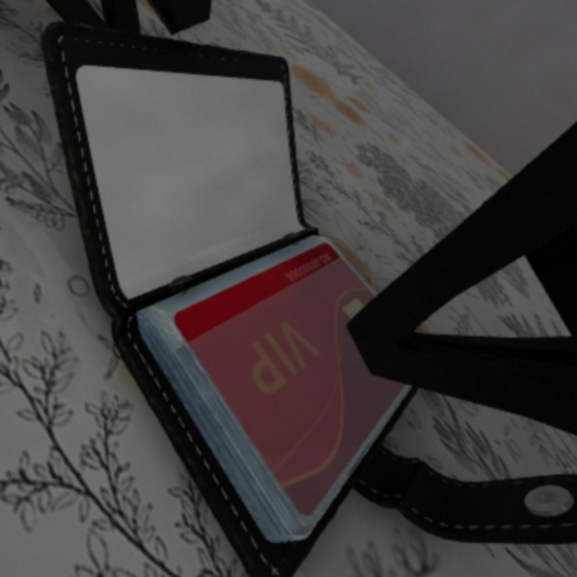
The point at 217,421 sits 3.5 inches from the camera.
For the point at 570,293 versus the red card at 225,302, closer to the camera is the point at 570,293.
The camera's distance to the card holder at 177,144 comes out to 4.3 inches.
